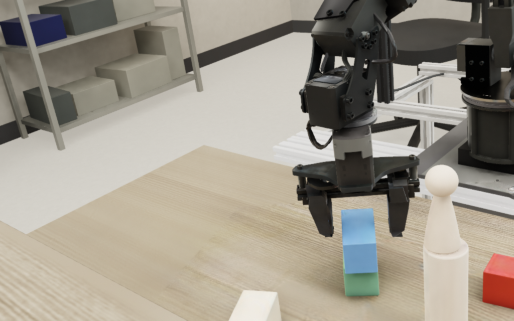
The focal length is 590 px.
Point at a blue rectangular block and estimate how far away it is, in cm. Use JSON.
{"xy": [365, 262], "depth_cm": 48.1}
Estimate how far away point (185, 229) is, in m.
0.654
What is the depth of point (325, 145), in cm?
46.5
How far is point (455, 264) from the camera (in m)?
0.390
